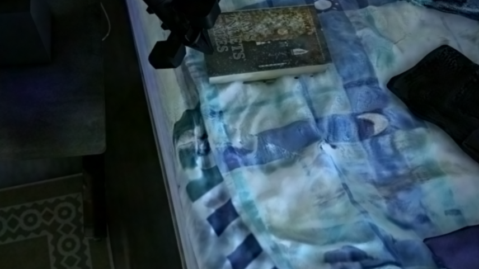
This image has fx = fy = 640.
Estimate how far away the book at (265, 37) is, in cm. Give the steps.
True size ≈ 15.6 cm
Opposite edges: (263, 8), (270, 82)
Size in the image = √((270 - 263)² + (82 - 8)²) = 74 px
Depth = focal length × true size / size in the image = 640 × 15.6 / 74 = 134.9 cm
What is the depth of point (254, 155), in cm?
119.2
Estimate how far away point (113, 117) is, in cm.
229.9
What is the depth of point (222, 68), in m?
1.212
